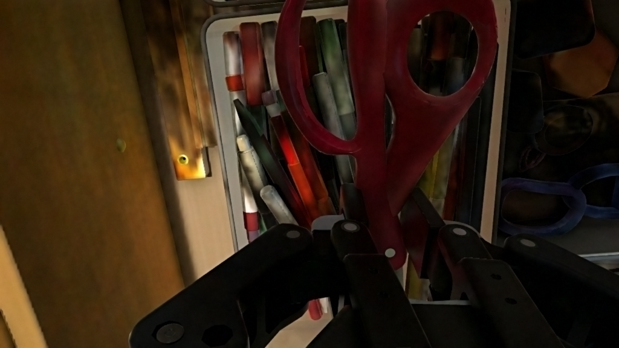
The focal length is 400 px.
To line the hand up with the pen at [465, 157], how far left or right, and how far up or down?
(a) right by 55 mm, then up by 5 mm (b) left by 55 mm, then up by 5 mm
a
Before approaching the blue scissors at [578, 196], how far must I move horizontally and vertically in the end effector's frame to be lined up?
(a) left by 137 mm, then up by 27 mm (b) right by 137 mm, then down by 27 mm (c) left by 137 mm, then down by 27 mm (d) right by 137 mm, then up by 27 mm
b
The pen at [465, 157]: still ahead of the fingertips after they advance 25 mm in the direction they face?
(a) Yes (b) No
a
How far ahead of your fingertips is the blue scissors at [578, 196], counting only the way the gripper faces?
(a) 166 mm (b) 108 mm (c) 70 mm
c
